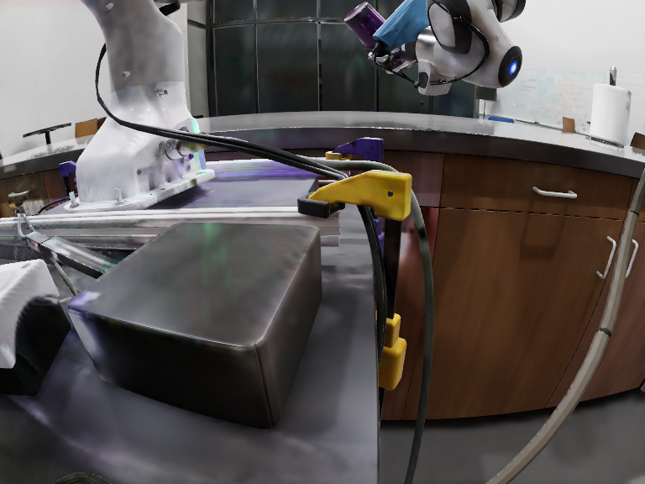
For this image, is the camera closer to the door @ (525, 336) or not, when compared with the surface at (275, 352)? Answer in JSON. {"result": false}
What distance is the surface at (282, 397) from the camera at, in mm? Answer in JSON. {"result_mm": 137}
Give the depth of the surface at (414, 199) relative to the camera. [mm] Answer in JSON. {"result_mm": 325}
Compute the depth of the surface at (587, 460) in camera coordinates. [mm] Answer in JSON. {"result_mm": 692}
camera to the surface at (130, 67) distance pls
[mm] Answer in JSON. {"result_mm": 331}
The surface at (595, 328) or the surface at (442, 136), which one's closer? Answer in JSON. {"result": "surface at (442, 136)"}
